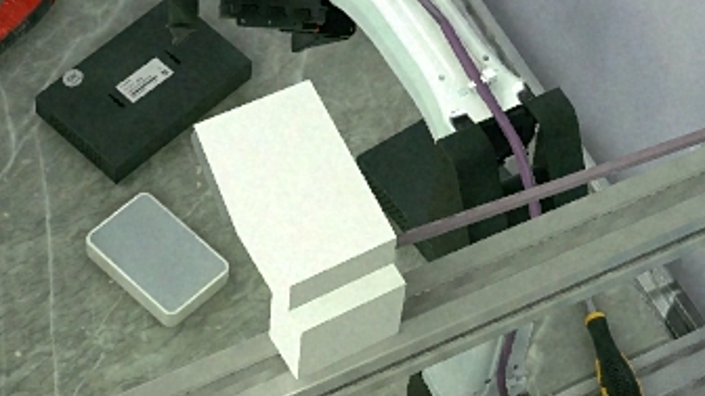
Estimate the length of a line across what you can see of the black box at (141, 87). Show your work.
Physical size ≈ 16.3 cm
Opposite edges: (71, 144), (215, 29)
Apparent size = √((215 - 71)² + (144 - 29)²) = 184 px
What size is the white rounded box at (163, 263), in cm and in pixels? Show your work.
Physical size ≈ 10.7 cm
Opposite edges: (110, 216), (204, 301)
Apparent size = √((204 - 110)² + (301 - 216)²) = 127 px
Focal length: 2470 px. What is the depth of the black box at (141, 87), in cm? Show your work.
Distance = focal length × physical size / apparent size = 2470 × 16.3 / 184 = 218.8 cm
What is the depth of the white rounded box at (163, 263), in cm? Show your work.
Distance = focal length × physical size / apparent size = 2470 × 10.7 / 127 = 208.1 cm
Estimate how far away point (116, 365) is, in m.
1.985
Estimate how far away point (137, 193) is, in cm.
206.9
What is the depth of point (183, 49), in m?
2.116
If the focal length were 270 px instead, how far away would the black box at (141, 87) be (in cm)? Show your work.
Distance = focal length × physical size / apparent size = 270 × 16.3 / 184 = 23.9 cm
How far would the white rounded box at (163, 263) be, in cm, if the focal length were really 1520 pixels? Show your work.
Distance = focal length × physical size / apparent size = 1520 × 10.7 / 127 = 128.1 cm
